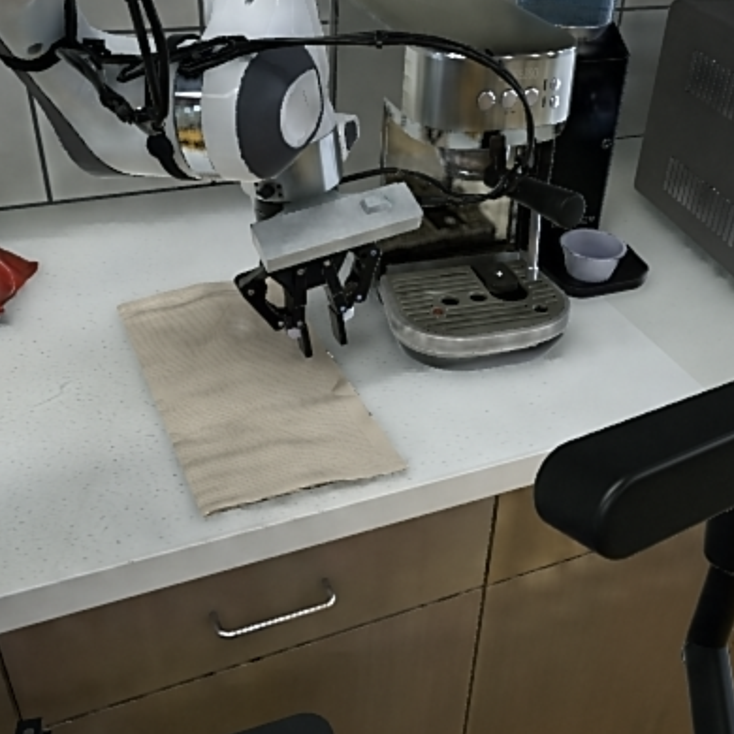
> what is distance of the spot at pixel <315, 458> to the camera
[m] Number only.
0.785
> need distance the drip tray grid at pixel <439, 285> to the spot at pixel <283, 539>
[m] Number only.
0.337
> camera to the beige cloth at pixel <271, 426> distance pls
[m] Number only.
0.820
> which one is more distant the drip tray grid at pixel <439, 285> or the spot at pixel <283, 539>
drip tray grid at pixel <439, 285>
